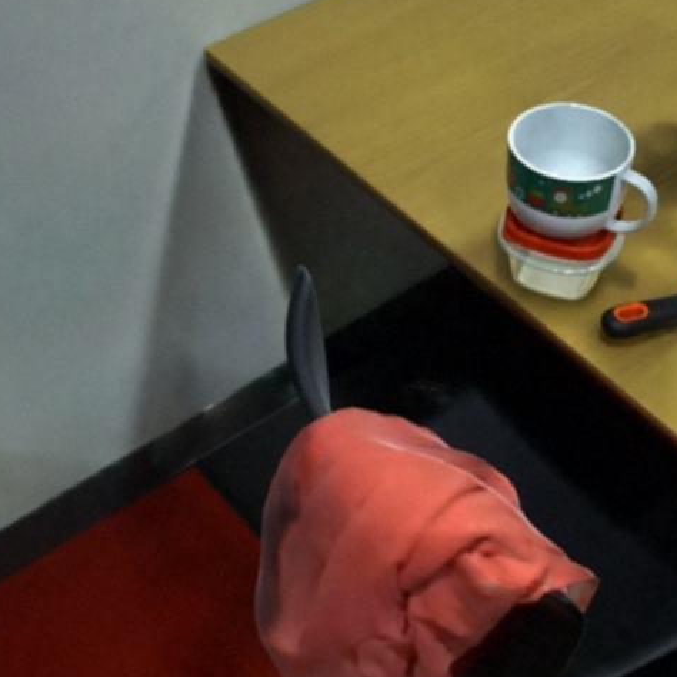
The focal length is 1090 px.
1. Given the coral cloth near (x=462, y=560) and the clear plastic container near (x=546, y=283), return the one closer to the camera.
Options: the clear plastic container | the coral cloth
the coral cloth
2. the white mug near (x=584, y=197), width
Options: 120mm | 80mm
120mm
3. How far does the white mug near (x=584, y=197) lie from the point of view of this shot?
Options: 1010mm | 2062mm
1010mm
